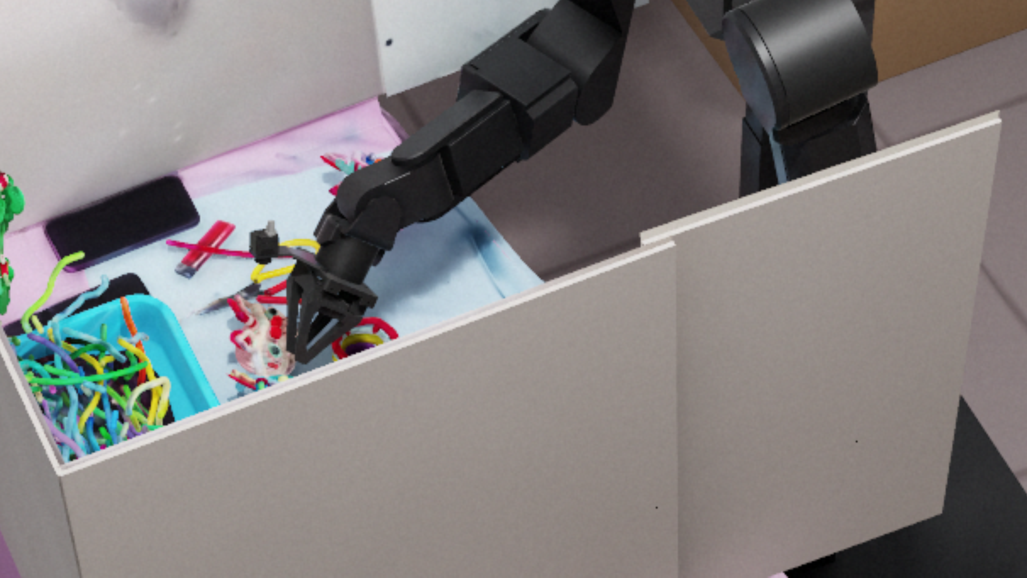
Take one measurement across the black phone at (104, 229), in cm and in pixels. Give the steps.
Real size ≈ 16.9 cm
Edges: (52, 249), (190, 198)
Size in the image = √((190 - 52)² + (249 - 198)²) = 147 px
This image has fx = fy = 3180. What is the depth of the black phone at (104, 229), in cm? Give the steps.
Distance from the camera = focal length × real size / size in the image = 3180 × 16.9 / 147 = 365.6 cm
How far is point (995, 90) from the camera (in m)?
4.727
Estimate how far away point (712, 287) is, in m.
2.851
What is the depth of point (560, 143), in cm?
469.8
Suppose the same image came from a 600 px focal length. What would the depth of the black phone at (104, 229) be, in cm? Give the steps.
Distance from the camera = focal length × real size / size in the image = 600 × 16.9 / 147 = 69.0 cm
